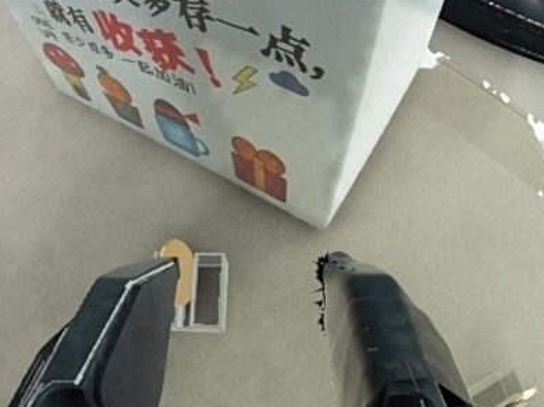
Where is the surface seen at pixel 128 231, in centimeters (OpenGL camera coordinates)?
(-6.4, -1.2, -18.1)

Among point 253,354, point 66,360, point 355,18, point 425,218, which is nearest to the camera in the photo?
point 66,360

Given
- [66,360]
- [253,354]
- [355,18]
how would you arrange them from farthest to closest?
[253,354]
[355,18]
[66,360]

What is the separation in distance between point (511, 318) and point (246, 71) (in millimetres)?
150

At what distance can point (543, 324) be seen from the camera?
0.522ft

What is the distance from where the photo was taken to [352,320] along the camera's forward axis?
60 millimetres

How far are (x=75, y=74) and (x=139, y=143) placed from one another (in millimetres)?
48

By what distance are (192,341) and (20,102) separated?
177 mm

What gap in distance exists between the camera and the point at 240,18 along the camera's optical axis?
9.7 centimetres

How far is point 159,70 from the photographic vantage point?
13.9 centimetres

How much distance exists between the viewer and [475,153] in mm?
197

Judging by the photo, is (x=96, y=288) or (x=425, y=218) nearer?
(x=96, y=288)

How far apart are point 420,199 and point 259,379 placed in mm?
107

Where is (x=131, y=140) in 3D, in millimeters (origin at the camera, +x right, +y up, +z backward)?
(-70, 32, -202)

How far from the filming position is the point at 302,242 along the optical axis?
17.8cm

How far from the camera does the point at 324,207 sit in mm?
159

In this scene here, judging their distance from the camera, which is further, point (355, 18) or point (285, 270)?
point (285, 270)

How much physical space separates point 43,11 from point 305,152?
12.4cm

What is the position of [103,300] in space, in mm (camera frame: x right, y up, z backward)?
(-26, -15, -61)

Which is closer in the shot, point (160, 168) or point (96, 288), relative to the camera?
point (96, 288)

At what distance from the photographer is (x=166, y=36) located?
0.392 feet

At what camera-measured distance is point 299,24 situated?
88 mm

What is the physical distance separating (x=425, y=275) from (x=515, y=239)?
0.05 m
